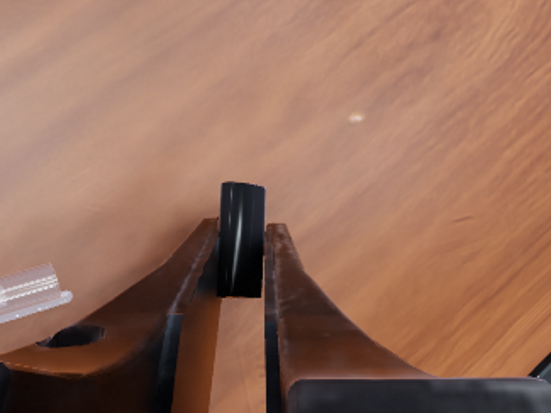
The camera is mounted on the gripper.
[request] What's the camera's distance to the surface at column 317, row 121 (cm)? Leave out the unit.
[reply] 20.0
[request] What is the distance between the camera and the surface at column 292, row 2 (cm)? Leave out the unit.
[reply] 19.2
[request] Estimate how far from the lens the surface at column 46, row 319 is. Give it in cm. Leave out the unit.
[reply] 17.1
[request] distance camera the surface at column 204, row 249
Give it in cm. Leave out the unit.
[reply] 12.2
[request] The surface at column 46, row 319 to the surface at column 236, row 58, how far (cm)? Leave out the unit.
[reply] 11.0
